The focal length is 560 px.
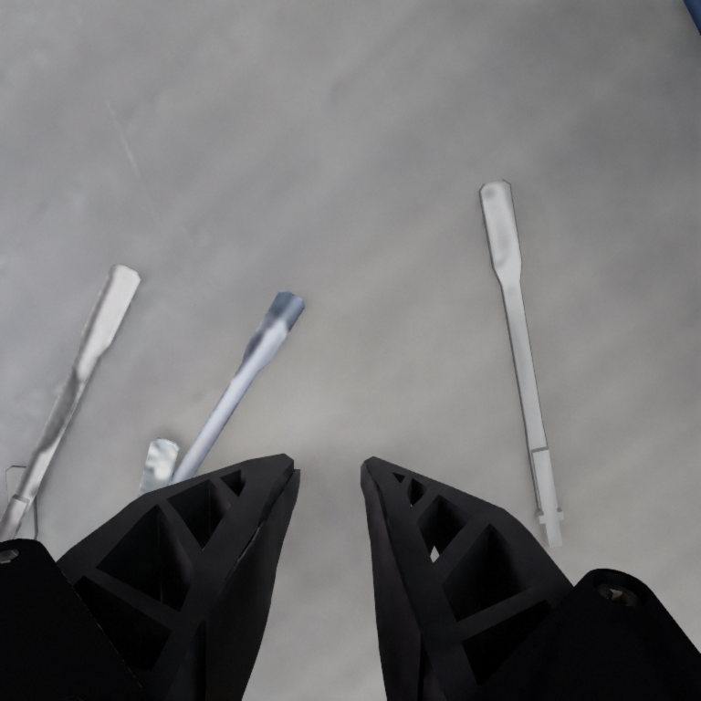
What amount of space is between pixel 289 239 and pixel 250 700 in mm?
147

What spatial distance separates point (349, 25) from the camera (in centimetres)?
12.9

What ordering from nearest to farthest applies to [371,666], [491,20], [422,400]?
[491,20]
[422,400]
[371,666]

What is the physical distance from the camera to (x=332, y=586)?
16.9cm

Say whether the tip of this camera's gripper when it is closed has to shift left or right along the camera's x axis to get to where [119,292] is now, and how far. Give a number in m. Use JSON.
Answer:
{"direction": "left", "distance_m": 0.055}

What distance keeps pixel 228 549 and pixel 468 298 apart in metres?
0.094

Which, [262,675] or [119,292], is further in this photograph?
[262,675]

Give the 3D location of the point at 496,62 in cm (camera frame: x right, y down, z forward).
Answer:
(3.4, -6.8, 13.1)

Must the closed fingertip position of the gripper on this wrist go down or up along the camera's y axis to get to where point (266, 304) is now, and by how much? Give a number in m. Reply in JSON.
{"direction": "up", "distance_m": 0.040}

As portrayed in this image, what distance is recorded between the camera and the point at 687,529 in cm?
16.4

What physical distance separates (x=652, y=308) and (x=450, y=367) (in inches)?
2.15

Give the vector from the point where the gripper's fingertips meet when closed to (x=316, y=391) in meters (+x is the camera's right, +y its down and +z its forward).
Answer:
(-0.005, -0.017, 0.026)

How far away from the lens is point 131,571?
82 millimetres

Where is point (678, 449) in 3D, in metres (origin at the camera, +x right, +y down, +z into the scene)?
(0.092, 0.028, 0.157)

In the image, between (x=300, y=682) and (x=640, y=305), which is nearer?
(x=640, y=305)

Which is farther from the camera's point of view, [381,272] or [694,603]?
[694,603]

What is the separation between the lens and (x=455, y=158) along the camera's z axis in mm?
137

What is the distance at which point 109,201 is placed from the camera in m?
0.140

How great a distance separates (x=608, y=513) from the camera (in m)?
0.162

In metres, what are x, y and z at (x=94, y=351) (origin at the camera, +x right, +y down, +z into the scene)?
(-0.068, 0.000, 0.147)

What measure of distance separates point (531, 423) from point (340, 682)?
10.4 centimetres

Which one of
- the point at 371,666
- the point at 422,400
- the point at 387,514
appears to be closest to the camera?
the point at 387,514

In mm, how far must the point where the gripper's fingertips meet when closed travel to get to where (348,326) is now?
41

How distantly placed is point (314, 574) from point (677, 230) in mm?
138

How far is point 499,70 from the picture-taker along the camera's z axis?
0.132m

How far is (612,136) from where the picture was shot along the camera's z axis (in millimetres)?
136
